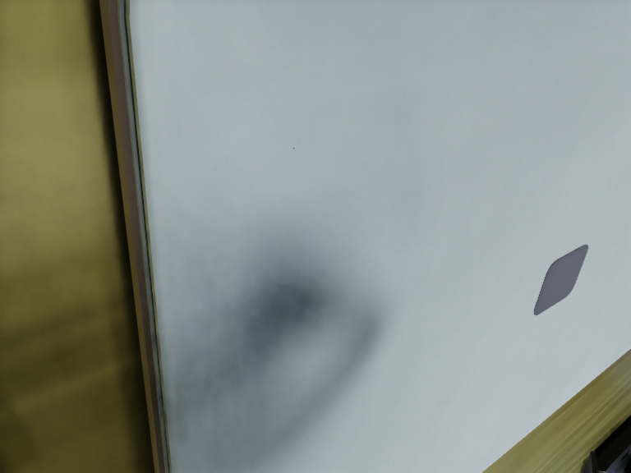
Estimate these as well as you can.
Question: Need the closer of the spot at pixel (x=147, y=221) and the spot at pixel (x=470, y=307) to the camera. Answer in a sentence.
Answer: The spot at pixel (x=147, y=221) is in front.

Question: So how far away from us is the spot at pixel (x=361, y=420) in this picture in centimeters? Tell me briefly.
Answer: Approximately 15.0 centimeters.

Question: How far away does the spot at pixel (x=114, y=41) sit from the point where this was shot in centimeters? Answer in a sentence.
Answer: The camera is 7.3 centimeters from the spot at pixel (x=114, y=41).

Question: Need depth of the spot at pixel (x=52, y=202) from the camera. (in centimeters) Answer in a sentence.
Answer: I'd say 8.7 centimeters.

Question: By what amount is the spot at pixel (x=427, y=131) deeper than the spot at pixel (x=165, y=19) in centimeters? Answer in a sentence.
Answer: I'd say 4.3 centimeters.

